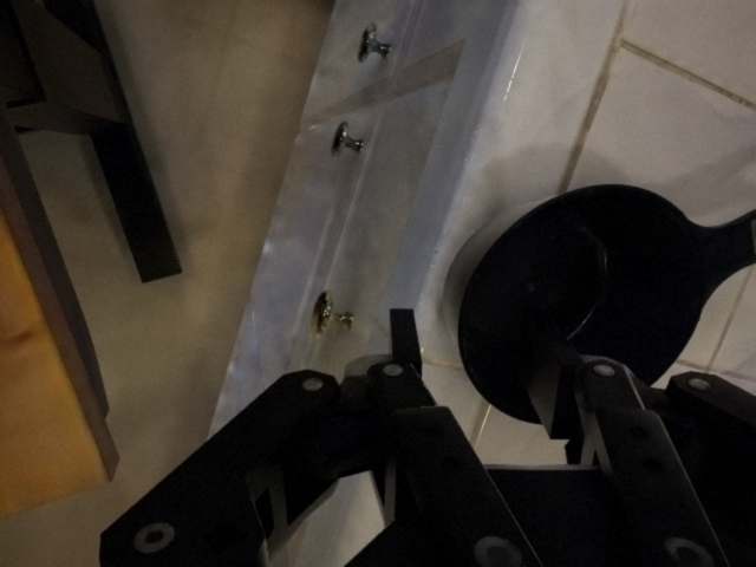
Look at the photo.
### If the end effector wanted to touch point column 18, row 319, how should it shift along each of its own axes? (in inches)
left by 8.5, then down by 1.8, then forward by 4.4

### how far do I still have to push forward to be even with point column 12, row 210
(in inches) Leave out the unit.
5.2

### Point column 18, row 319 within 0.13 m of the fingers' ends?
no

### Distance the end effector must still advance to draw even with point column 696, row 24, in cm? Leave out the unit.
8.1

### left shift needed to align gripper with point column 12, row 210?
yes

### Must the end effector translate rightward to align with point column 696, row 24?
yes

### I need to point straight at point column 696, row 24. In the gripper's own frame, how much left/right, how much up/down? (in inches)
right by 3.8, then up by 3.7

